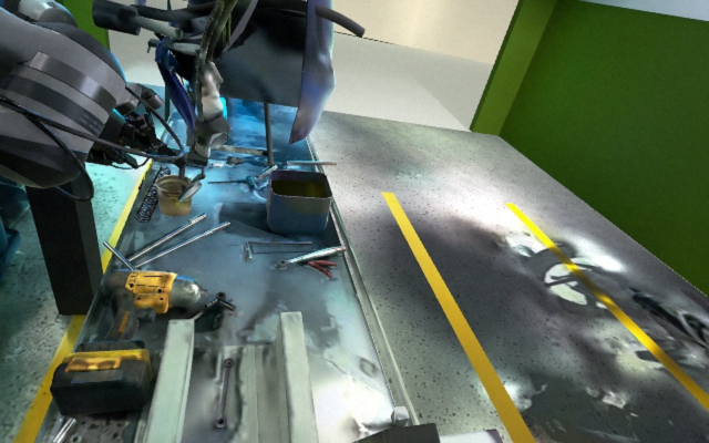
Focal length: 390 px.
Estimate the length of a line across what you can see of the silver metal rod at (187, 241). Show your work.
True size ≈ 25.7 cm
Opposite edges: (134, 267), (229, 222)
Apparent size = √((229 − 134)² + (267 − 222)²) = 105 px
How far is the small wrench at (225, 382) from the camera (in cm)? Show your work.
True size ≈ 12.7 cm
Opposite edges: (220, 429), (229, 357)
Apparent size = √((229 − 220)² + (429 − 357)²) = 73 px
Depth = focal length × true size / apparent size = 390 × 12.7 / 73 = 67.8 cm
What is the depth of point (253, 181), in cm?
123.6
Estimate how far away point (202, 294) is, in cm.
77.1
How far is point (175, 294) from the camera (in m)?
0.743
